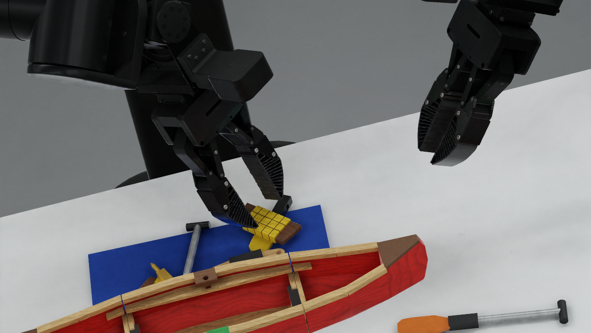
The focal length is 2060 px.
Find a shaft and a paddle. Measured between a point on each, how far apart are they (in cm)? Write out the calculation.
Shaft: at (201, 226), depth ≈ 224.9 cm
Paddle: at (453, 322), depth ≈ 208.4 cm
Difference across the image ≈ 27.8 cm
Depth difference = 224.9 − 208.4 = 16.5 cm
Total distance = √(difference across the image² + depth difference²) = √(27.8² + 16.5²) = 32.3 cm
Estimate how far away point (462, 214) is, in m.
2.212
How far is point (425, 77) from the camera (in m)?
3.555
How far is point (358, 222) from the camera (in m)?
2.229
